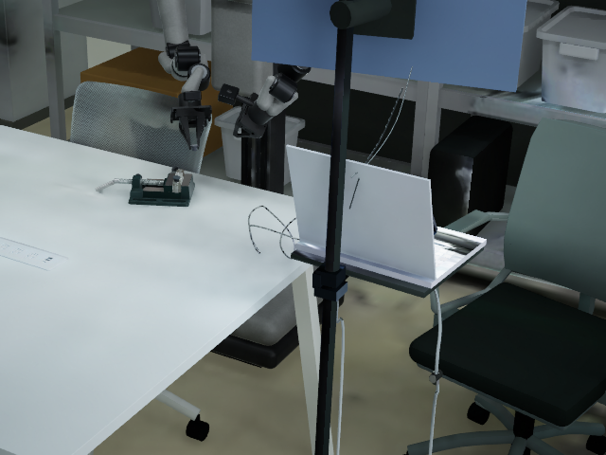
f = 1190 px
How far apart are the surface at x=352, y=187 and the flat white strip near x=51, y=260 in real space, point to point?
=> 0.74 m
Range to the bench vise near x=154, y=190?
=> 2.95 m
How much is the distance from the bench vise near x=154, y=190 to the surface at x=252, y=154?
=> 0.71 m
How far back from the lens is the flat white strip near x=51, y=260?
=> 2.65 m
